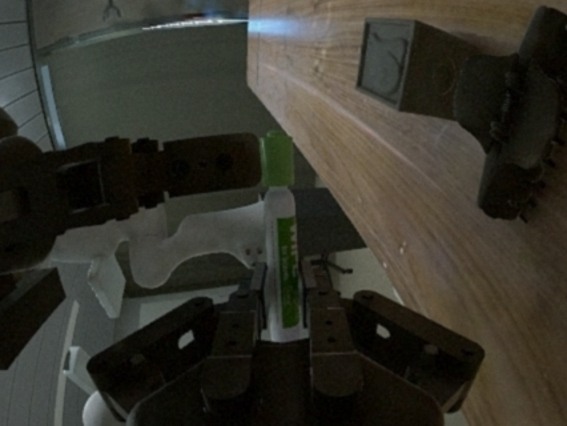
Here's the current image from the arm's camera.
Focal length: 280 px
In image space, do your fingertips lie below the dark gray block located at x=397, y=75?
yes
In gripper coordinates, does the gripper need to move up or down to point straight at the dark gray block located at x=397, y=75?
up
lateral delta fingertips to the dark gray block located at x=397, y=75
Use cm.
6.2 centimetres right
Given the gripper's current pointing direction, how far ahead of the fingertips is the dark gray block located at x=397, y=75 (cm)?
0.7 centimetres
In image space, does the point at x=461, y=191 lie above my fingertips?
yes
